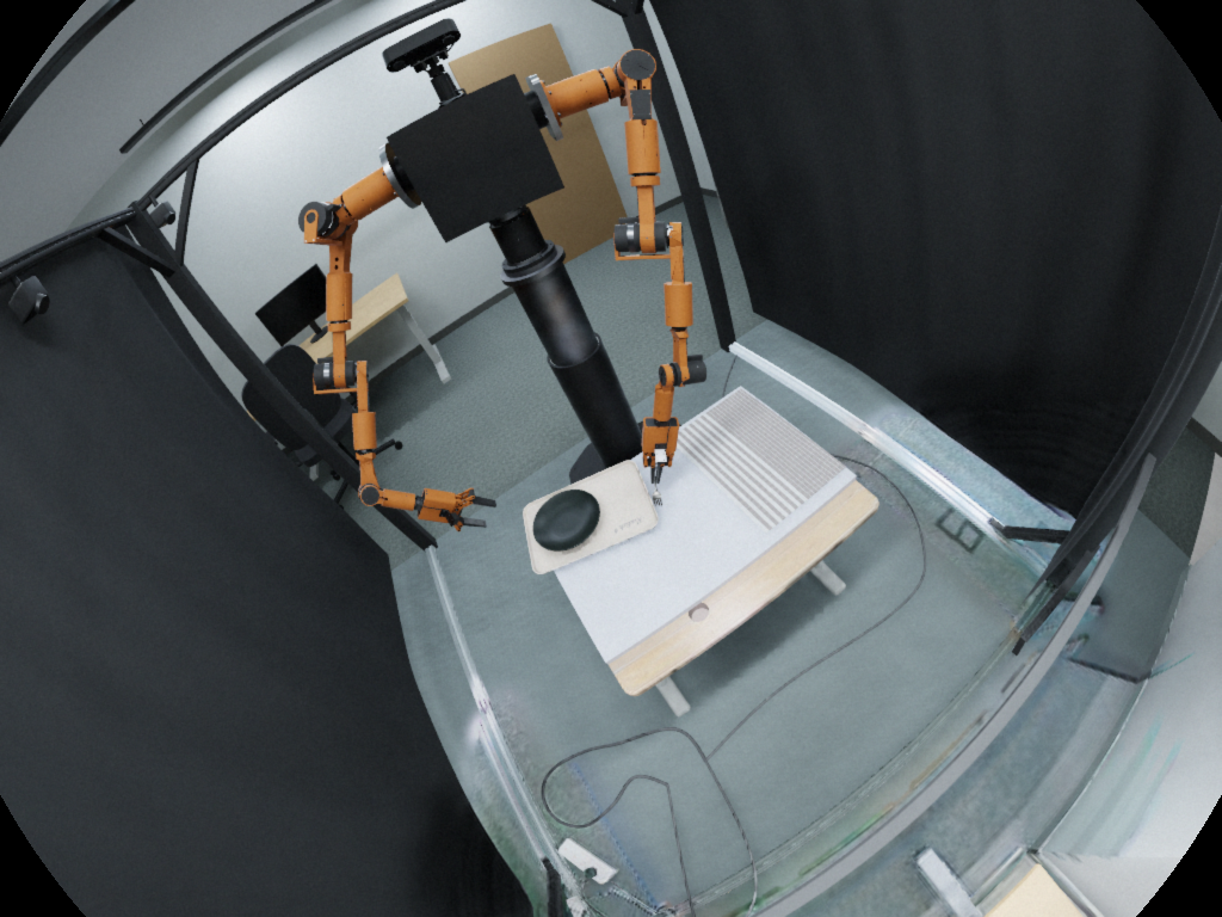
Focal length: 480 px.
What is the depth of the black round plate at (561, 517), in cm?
138.0
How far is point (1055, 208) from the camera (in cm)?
69.6
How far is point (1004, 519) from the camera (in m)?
1.434
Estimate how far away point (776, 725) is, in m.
1.340
